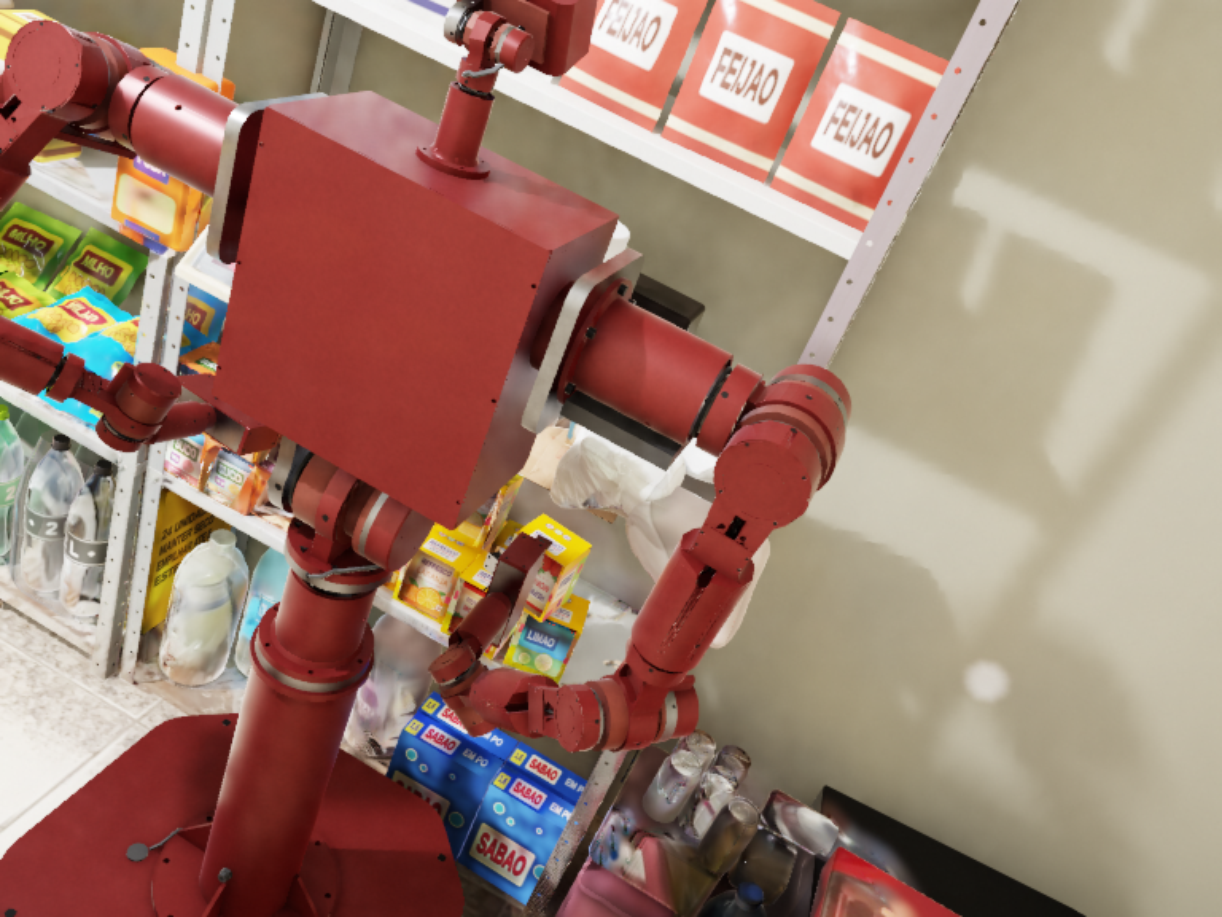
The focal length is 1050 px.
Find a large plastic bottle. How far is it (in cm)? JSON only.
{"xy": [191, 640], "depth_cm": 192.2}
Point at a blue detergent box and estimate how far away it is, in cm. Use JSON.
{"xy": [525, 760], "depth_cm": 186.7}
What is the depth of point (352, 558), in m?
1.149
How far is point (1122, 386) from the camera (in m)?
1.449
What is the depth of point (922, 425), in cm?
157.1
